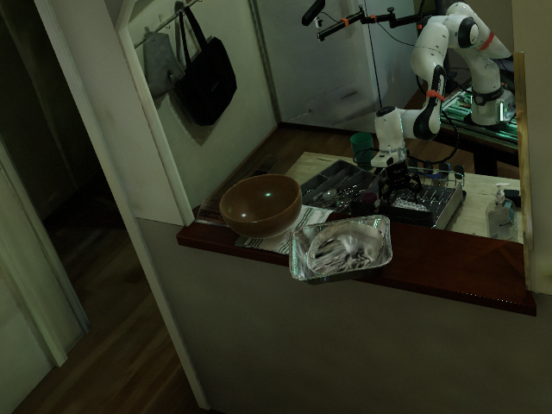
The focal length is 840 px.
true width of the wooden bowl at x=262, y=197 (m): 0.27
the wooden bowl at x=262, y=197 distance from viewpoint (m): 2.92
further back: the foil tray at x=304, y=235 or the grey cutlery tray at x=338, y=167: grey cutlery tray
